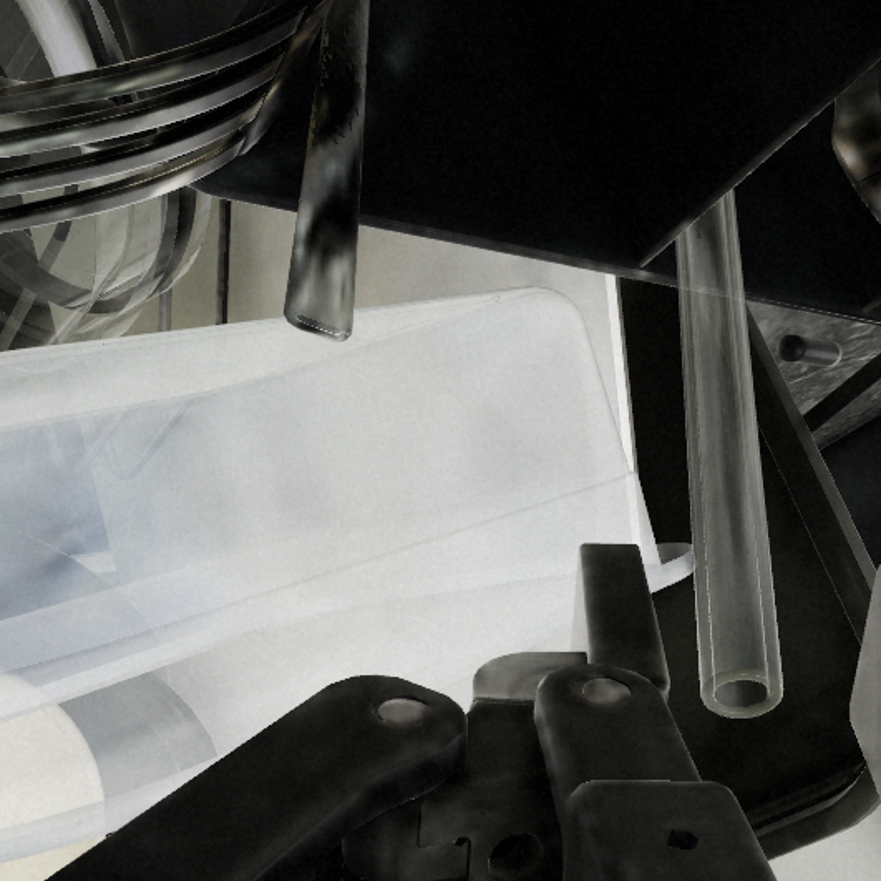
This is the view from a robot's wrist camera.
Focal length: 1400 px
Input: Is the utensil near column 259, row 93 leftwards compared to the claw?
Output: yes
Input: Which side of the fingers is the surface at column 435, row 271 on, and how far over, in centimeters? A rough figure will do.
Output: 5 cm to the left
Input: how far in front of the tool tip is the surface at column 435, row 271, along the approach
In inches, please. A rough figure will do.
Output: 6 in
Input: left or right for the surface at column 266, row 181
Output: left
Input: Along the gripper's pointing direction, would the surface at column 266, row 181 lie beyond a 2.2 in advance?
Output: no
